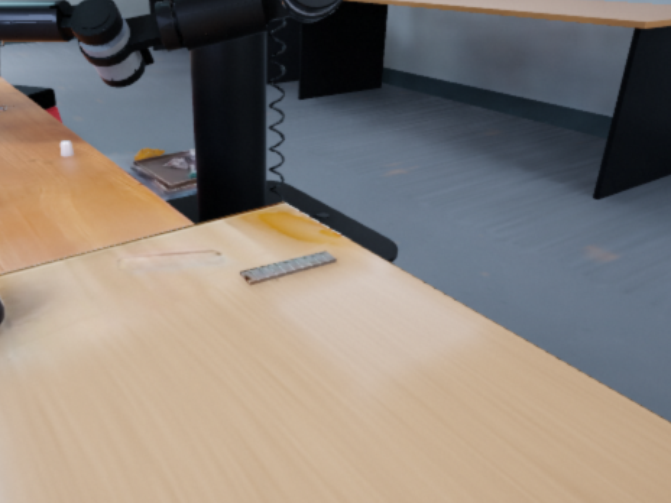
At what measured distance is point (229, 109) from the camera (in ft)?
3.733

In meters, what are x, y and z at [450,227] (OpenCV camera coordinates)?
(0.448, -0.098, 2.415)

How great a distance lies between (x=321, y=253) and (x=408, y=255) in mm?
1693

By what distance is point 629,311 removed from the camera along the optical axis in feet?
6.341

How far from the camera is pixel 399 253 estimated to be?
2190mm

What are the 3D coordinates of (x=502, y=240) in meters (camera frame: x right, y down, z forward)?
(0.623, -0.045, 2.333)

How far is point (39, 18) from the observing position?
2.169 feet

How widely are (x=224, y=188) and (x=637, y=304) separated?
55.68 inches

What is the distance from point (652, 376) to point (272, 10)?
142.6 cm

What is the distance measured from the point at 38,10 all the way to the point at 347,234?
860 mm

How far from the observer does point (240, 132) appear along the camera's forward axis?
3.828 feet

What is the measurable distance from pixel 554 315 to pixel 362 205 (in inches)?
37.67

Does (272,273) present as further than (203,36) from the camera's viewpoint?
No

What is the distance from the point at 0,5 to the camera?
0.665m

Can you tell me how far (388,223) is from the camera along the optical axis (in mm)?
2423

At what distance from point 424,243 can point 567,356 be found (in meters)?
0.712

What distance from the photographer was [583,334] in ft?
5.918

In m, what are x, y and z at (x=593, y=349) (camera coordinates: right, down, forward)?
(0.701, 0.265, 1.744)

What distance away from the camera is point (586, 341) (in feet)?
5.815
